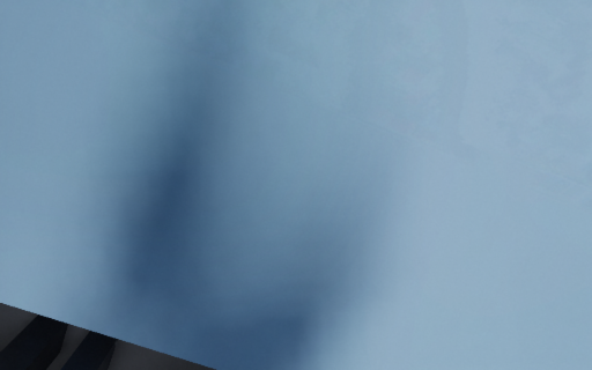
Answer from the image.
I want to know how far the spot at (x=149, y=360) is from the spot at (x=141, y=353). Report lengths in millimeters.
Roughly 21 mm
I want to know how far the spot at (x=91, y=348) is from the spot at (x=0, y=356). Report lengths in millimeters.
Roughly 130 mm
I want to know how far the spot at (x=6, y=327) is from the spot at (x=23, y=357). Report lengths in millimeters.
Roughly 153 mm
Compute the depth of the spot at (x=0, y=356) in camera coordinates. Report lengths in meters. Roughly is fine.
Roughly 0.61 m
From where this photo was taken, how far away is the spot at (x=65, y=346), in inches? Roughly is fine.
Roughly 29 in
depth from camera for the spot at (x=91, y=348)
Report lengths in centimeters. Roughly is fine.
Roughly 69 cm
